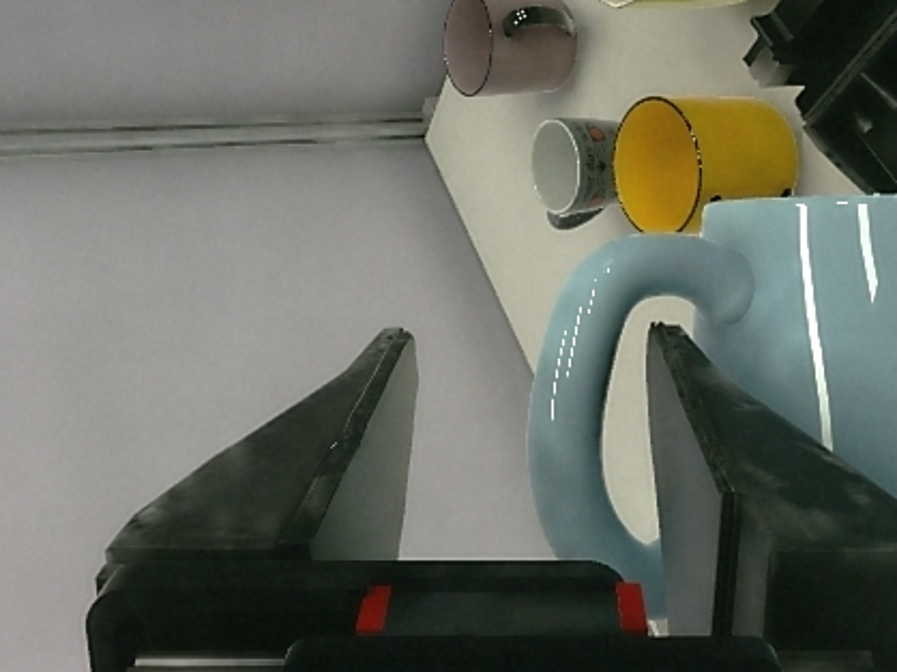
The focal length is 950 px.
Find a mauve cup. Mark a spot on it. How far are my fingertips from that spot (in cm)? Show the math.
Where the fingertips would meet: pixel (536, 394), depth: about 19.0 cm
Mauve cup: pixel (492, 56), depth: about 75.7 cm
Forward = object depth - fingertip depth = 75.7 - 19.0 = 56.7 cm
Right of the fingertips: about -3.6 cm
Down from the fingertips: about -15.1 cm
Total distance = sqrt(forward^2 + right^2 + down^2) = sqrt(56.7^2 + (-3.6)^2 + (-15.1)^2) = 58.8 cm
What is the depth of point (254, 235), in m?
0.968
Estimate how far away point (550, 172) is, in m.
0.721
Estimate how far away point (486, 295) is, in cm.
102.0
